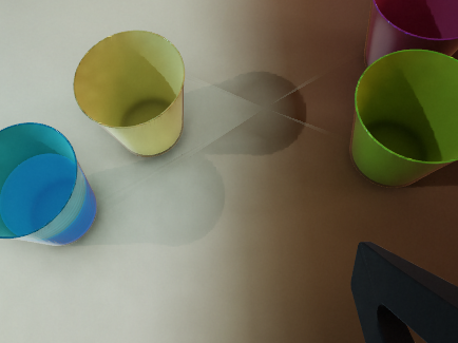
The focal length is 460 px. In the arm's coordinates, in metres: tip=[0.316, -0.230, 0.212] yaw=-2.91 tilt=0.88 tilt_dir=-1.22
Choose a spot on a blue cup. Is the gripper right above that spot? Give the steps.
Blue cup: pixel (52, 188)
Spot straight below the gripper: (222, 319)
Offset right in the picture ≈ -0.115 m
Offset up in the picture ≈ 0.085 m
Picture right, in the arm's axes = (cos(yaw), sin(yaw)) = (cos(-2.91), sin(-2.91)) = (-0.973, -0.230)
Picture up, in the arm's axes = (-sin(yaw), cos(yaw)) = (0.230, -0.973)
Move = offset right * picture right + offset up * picture up = -0.115 * (-0.973, -0.230) + 0.085 * (0.230, -0.973) = (0.131, -0.056) m
New position = tip + move = (0.316, -0.230) + (0.131, -0.056) = (0.447, -0.286) m
Distance to move = sqrt(0.131^2 + (-0.056)^2) = 0.142 m
Lined up (within 0.02 m)? 0.142 >= 0.02, so no
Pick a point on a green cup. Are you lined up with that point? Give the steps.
Green cup: pixel (412, 99)
Spot straight below the gripper: (222, 319)
Offset right in the picture ≈ 0.140 m
Offset up in the picture ≈ 0.141 m
Picture right, in the arm's axes = (cos(yaw), sin(yaw)) = (cos(-2.91), sin(-2.91)) = (-0.973, -0.230)
Picture up, in the arm's axes = (-sin(yaw), cos(yaw)) = (0.230, -0.973)
Move = offset right * picture right + offset up * picture up = 0.140 * (-0.973, -0.230) + 0.141 * (0.230, -0.973) = (-0.104, -0.169) m
New position = tip + move = (0.316, -0.230) + (-0.104, -0.169) = (0.212, -0.399) m
Distance to move = sqrt((-0.104)^2 + (-0.169)^2) = 0.198 m
Lined up (within 0.02 m)? 0.198 >= 0.02, so no
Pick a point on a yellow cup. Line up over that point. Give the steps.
Yellow cup: pixel (119, 83)
Spot straight below the gripper: (222, 319)
Offset right in the picture ≈ -0.073 m
Offset up in the picture ≈ 0.171 m
Picture right, in the arm's axes = (cos(yaw), sin(yaw)) = (cos(-2.91), sin(-2.91)) = (-0.973, -0.230)
Picture up, in the arm's axes = (-sin(yaw), cos(yaw)) = (0.230, -0.973)
Move = offset right * picture right + offset up * picture up = -0.073 * (-0.973, -0.230) + 0.171 * (0.230, -0.973) = (0.110, -0.150) m
New position = tip + move = (0.316, -0.230) + (0.110, -0.150) = (0.426, -0.380) m
Distance to move = sqrt(0.110^2 + (-0.150)^2) = 0.186 m
Lined up before the move (within 0.02 m)? 0.186 >= 0.02, so no
